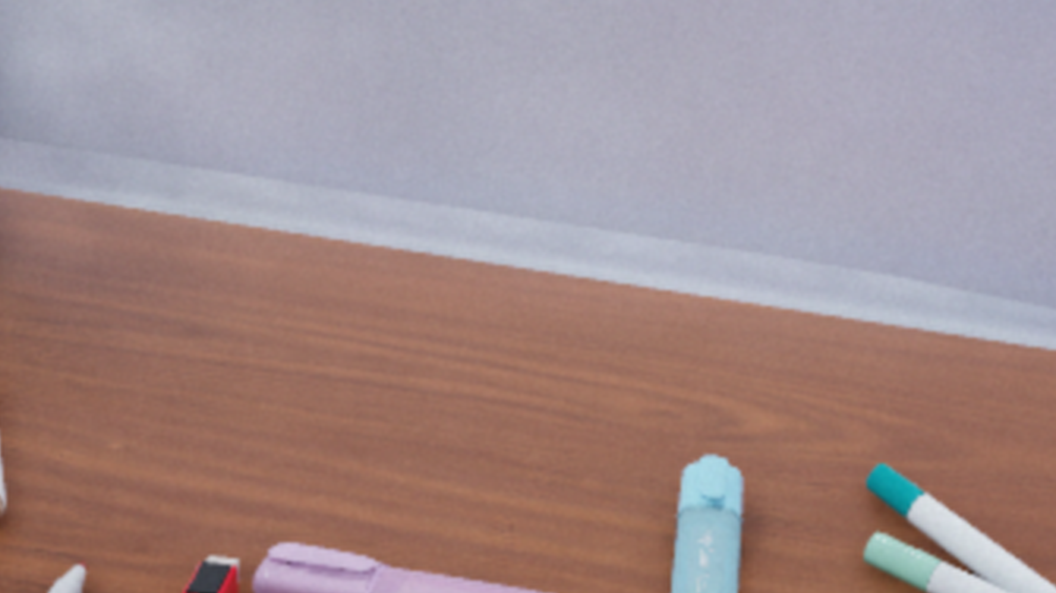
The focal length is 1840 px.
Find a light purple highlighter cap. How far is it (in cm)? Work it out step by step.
Pixel: (294, 566)
Edge pixels: (259, 570), (368, 589)
Apparent span = √((368 − 259)² + (589 − 570)²) = 111 px
Actual span ≈ 3.8 cm
Depth = focal length × actual span ÷ apparent span = 1840 × 3.8 ÷ 111 = 63.0 cm
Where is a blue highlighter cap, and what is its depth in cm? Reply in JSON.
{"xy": [698, 490], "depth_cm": 69.5}
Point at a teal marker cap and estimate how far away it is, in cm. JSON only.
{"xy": [884, 474], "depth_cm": 73.5}
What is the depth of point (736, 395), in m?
0.821
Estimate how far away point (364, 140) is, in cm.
99.2
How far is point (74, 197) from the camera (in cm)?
103.0
